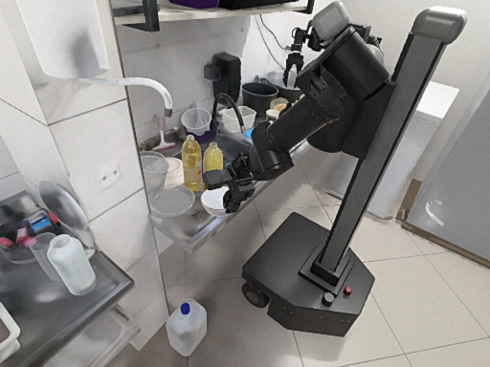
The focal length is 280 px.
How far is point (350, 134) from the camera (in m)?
0.983
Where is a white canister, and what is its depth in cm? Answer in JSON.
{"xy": [183, 336], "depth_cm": 125.7}
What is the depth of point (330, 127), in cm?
96.4
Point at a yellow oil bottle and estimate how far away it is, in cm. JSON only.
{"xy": [193, 156], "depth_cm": 103.9}
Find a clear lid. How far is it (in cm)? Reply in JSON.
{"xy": [168, 205], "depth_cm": 108.1}
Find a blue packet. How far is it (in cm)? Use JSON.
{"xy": [46, 225], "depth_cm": 87.3}
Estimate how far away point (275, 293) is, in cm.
140.2
